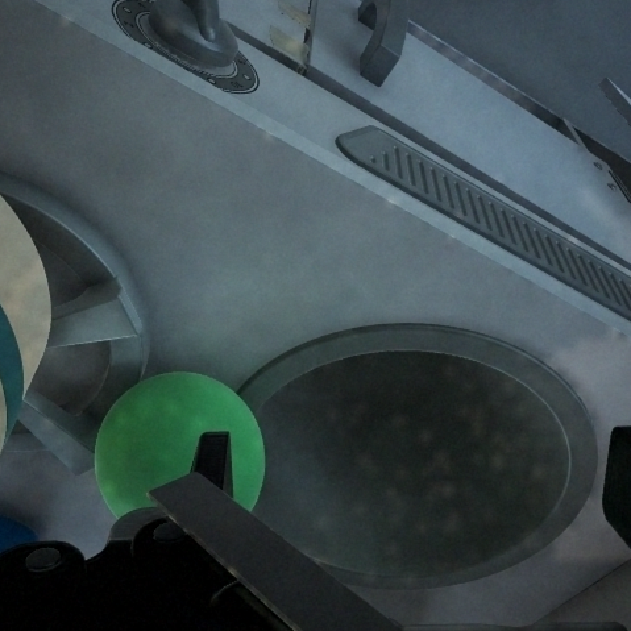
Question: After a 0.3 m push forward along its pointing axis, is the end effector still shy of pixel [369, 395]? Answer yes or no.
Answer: No

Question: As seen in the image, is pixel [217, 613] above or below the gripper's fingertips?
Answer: Below

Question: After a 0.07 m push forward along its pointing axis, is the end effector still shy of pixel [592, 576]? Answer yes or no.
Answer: Yes

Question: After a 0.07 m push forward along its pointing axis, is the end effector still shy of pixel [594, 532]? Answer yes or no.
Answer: Yes

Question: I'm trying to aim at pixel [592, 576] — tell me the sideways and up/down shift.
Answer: Right 0.123 m; down 0.142 m

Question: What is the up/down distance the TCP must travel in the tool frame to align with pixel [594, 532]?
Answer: Down 0.112 m

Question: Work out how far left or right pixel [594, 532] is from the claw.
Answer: Right 0.116 m

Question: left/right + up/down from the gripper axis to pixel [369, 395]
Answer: Right 0.019 m; down 0.068 m

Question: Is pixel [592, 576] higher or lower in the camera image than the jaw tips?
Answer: Lower

